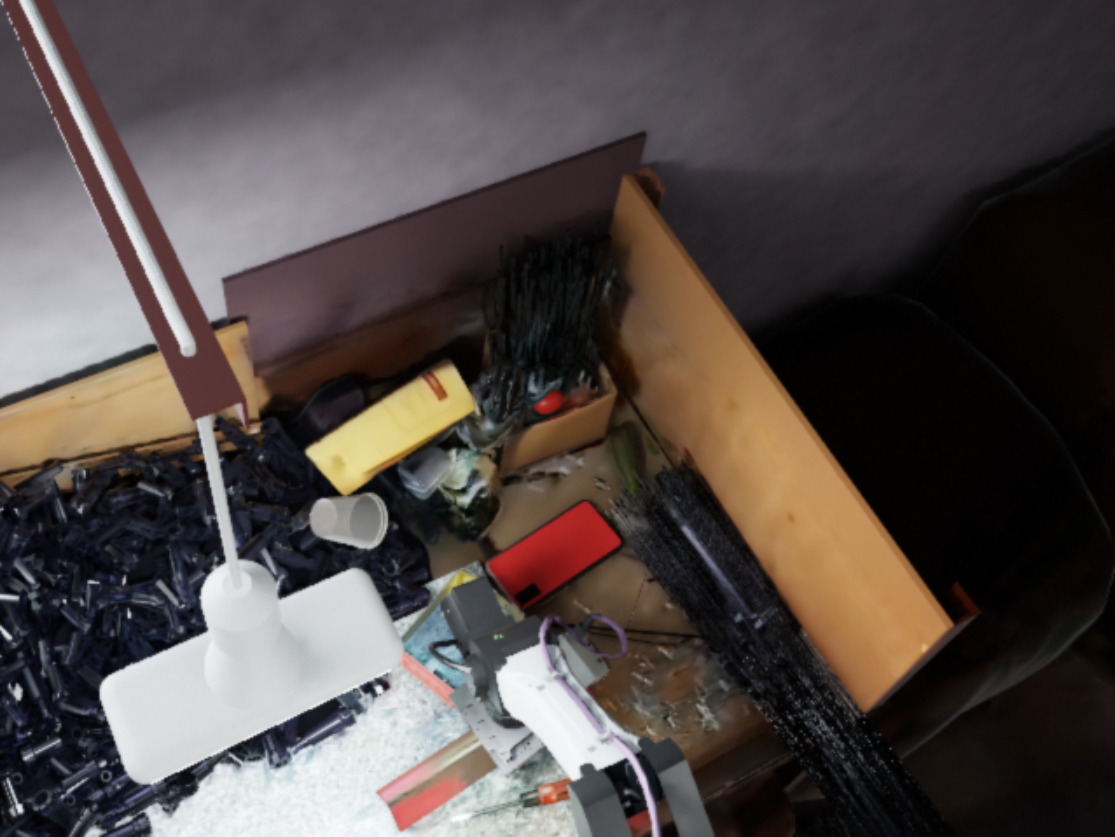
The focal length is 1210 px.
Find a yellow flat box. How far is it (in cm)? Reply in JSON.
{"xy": [399, 409], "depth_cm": 146.0}
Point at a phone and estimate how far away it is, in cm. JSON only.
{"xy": [537, 560], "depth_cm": 149.4}
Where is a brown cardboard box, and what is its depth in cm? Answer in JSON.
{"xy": [547, 444], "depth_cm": 155.7}
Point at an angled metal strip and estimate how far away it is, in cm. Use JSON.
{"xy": [455, 774], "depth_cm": 130.9}
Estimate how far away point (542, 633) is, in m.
1.10
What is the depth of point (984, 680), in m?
1.71
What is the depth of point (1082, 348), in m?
1.84
